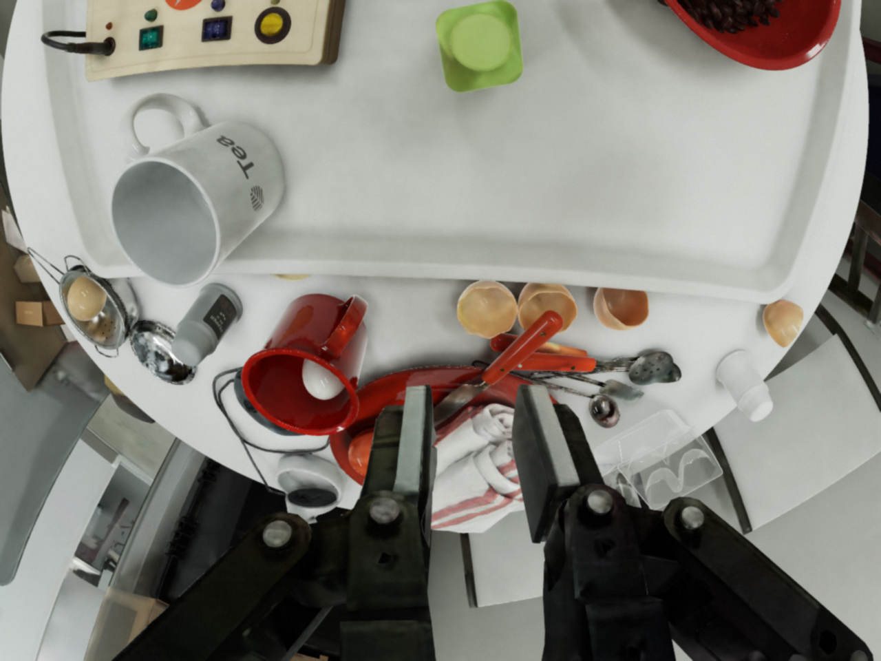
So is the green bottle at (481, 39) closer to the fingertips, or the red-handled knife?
the green bottle
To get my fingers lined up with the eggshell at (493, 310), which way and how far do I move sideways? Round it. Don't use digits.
right three centimetres
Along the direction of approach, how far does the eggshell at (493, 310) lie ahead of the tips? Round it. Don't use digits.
twenty centimetres
